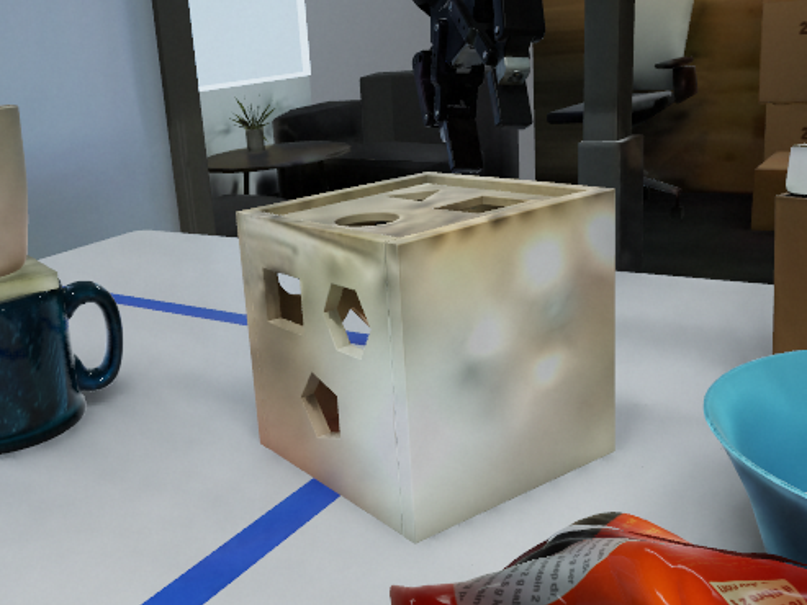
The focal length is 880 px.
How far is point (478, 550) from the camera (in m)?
0.40
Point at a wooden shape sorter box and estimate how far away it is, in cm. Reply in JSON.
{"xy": [449, 417], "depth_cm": 40.4}
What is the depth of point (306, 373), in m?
0.46
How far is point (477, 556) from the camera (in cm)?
39.3
